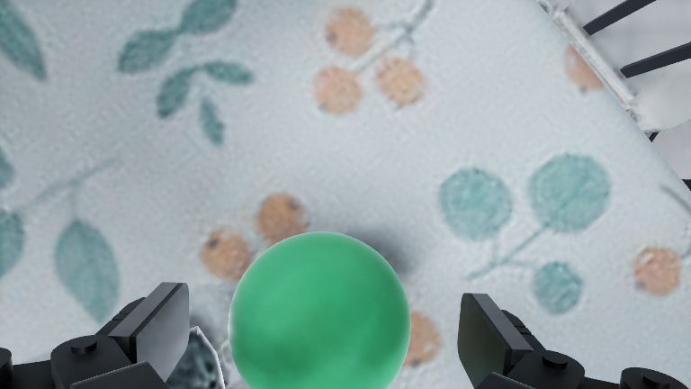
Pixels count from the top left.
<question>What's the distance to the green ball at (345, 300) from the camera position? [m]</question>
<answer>roughly 0.131 m</answer>
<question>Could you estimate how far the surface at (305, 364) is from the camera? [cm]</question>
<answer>roughly 12.7 cm</answer>
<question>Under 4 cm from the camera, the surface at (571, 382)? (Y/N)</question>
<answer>N</answer>
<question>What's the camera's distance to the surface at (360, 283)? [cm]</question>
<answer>roughly 13.5 cm</answer>
